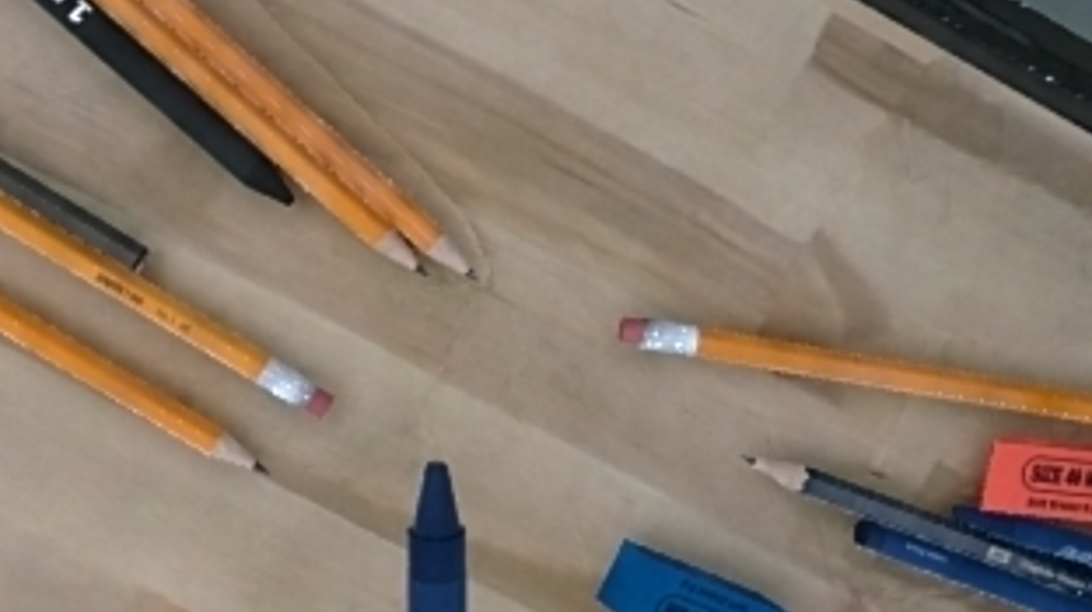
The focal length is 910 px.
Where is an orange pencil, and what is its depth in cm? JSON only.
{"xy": [222, 344], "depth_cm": 23.3}
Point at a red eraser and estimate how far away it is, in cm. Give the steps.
Location: (1079, 494)
Edge pixels: (1063, 517), (1070, 444)
Apparent size = √((1070 − 1063)² + (517 − 444)²) = 73 px
Physical size ≈ 2.0 cm
Depth = focal length × physical size / apparent size = 910 × 2.0 / 73 = 24.9 cm
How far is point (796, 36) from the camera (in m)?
0.23
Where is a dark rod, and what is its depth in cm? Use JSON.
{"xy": [43, 208], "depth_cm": 22.8}
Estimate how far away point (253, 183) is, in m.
0.23
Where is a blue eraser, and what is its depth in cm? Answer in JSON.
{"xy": [694, 596], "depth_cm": 24.5}
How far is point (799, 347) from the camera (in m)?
0.24
